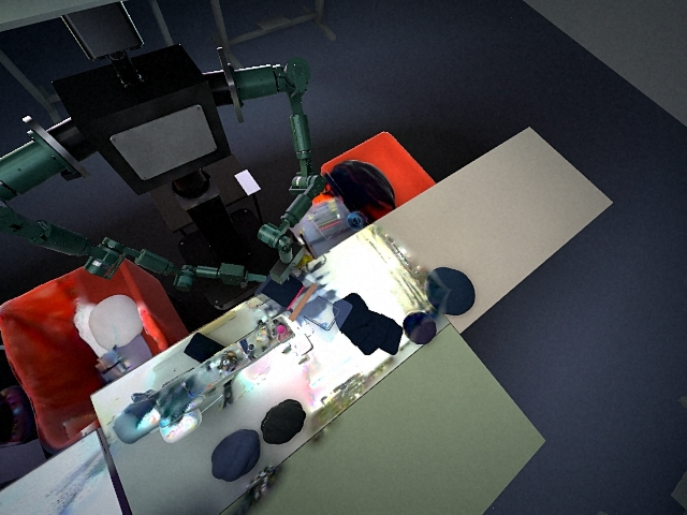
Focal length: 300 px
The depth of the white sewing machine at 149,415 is 2.8ft.
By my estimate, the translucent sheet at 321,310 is 4.1ft from the camera.
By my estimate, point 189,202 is 3.7ft from the camera.
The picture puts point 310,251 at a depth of 5.6ft.
